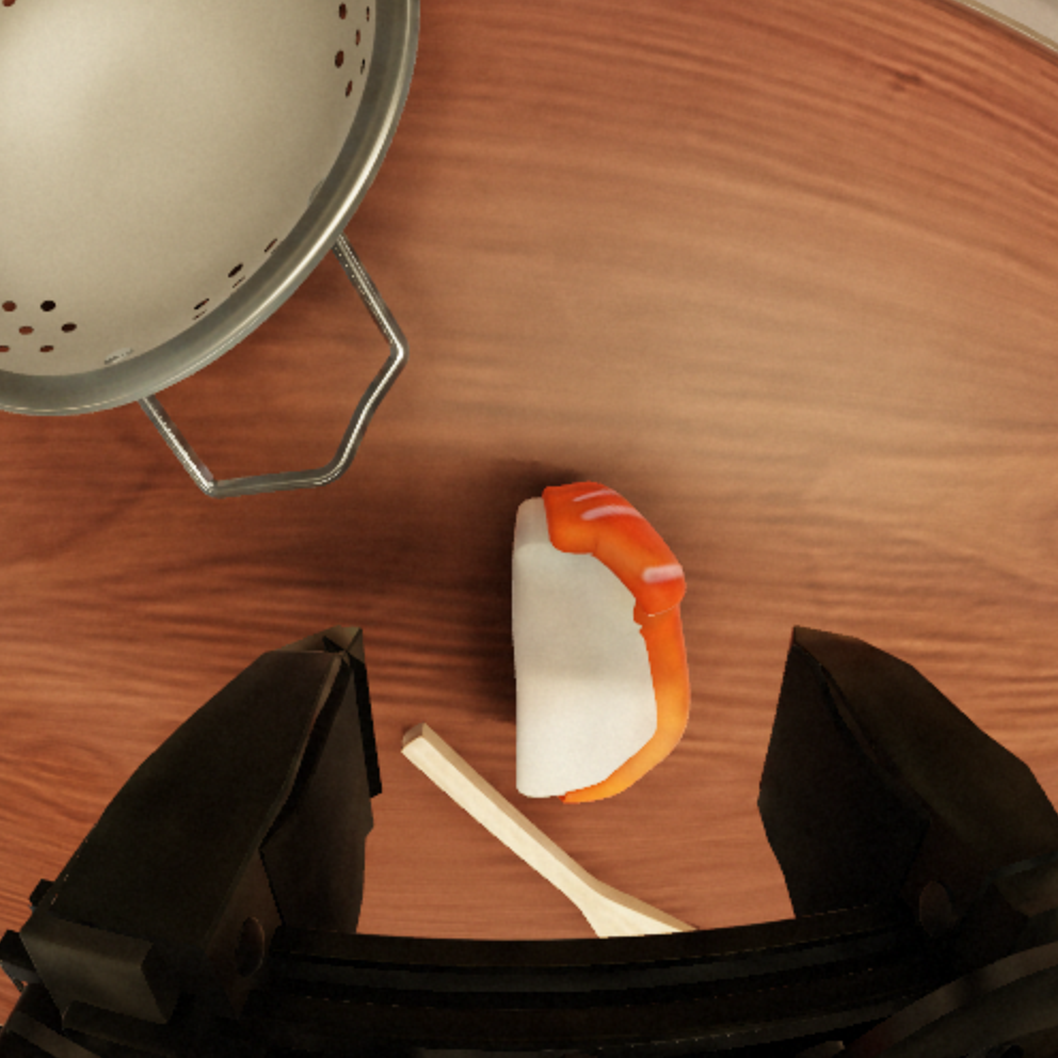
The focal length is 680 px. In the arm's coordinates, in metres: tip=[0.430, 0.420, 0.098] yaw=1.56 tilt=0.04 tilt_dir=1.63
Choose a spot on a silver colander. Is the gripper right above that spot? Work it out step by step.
Silver colander: at (182, 150)
Going straight down, the gripper lands at: (555, 635)
Gap right in the image ~ -0.062 m
Gap up in the image ~ 0.080 m
Image right, in the arm's axes = (cos(yaw), sin(yaw)) = (cos(1.56), sin(1.56)) = (0.011, 1.000)
Image up, in the arm's axes = (-sin(yaw), cos(yaw)) = (-1.000, 0.011)
Move = gap right * image right + gap up * image up = -0.062 * (0.011, 1.000) + 0.080 * (-1.000, 0.011) = (-0.081, -0.061) m
Target = tip + move = (0.430, 0.420) + (-0.081, -0.061) = (0.349, 0.359) m
Length of the move = sqrt((-0.081)**2 + (-0.061)**2) = 0.101 m
Lined up (within 0.02 m)? 0.101 >= 0.02, so no
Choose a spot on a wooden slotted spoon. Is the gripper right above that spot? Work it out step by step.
Wooden slotted spoon: at (449, 771)
Going straight down, the gripper lands at: (555, 635)
Gap right in the image ~ -0.020 m
Gap up in the image ~ -0.044 m
Image right, in the arm's axes = (cos(yaw), sin(yaw)) = (cos(1.56), sin(1.56)) = (0.011, 1.000)
Image up, in the arm's axes = (-sin(yaw), cos(yaw)) = (-1.000, 0.011)
Move = gap right * image right + gap up * image up = -0.020 * (0.011, 1.000) + (-0.044) * (-1.000, 0.011) = (0.044, -0.020) m
Target = tip + move = (0.430, 0.420) + (0.044, -0.020) = (0.474, 0.400) m
Length of the move = sqrt(0.044**2 + (-0.020)**2) = 0.048 m
Lined up (within 0.02 m)? 0.048 >= 0.02, so no
